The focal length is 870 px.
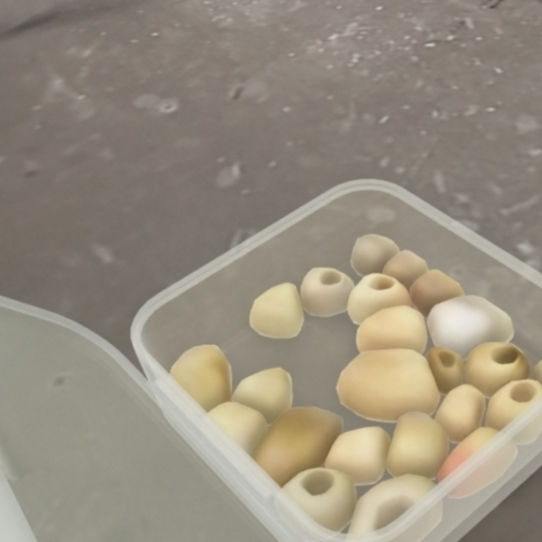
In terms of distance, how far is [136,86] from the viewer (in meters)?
0.228

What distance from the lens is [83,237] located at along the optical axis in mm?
186

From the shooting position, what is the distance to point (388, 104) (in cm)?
20.8

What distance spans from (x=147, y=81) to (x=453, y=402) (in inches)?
5.30

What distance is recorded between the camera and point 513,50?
21.8 centimetres

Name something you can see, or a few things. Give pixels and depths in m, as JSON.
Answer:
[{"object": "dental crown", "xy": [397, 385], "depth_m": 0.132}]

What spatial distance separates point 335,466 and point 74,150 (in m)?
0.116

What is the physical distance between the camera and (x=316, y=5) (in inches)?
9.77

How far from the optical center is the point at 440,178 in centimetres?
18.5

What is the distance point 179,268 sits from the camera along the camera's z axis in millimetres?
175

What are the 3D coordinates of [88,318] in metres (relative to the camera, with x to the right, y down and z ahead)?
(-0.035, 0.009, 0.169)

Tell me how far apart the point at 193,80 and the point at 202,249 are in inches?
2.60

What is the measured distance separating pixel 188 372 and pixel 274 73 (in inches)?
4.29

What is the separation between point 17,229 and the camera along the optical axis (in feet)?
0.628

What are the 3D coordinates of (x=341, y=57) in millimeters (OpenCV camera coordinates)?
(19, -56, 226)
